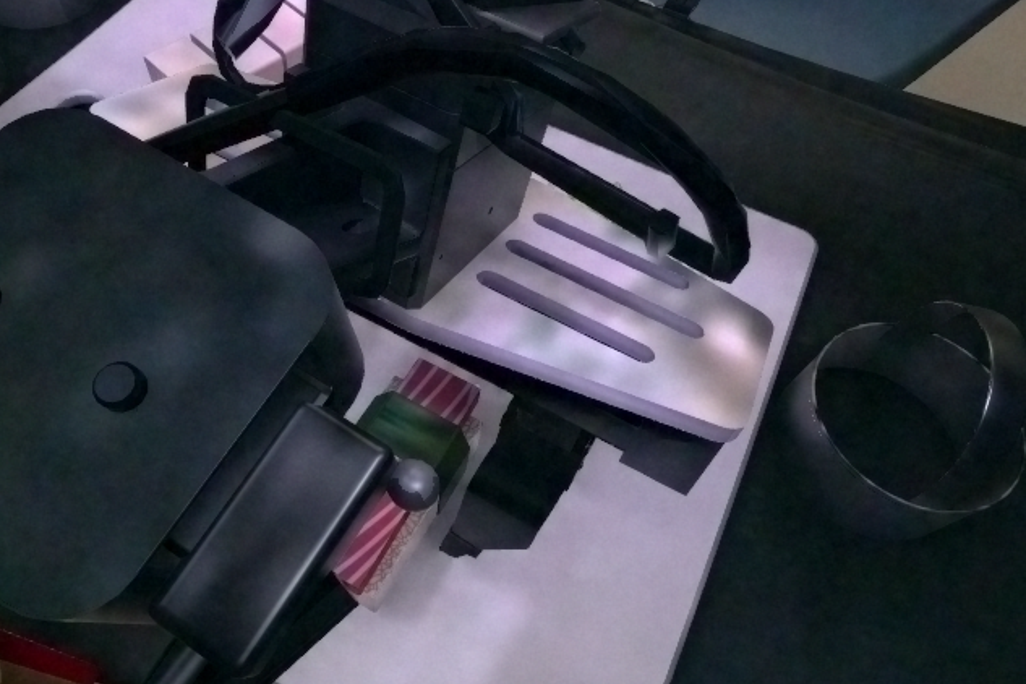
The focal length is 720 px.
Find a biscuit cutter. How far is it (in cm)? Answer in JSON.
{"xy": [806, 456], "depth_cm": 26.7}
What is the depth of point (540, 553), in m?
0.25
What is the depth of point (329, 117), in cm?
10.2
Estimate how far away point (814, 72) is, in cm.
39.8
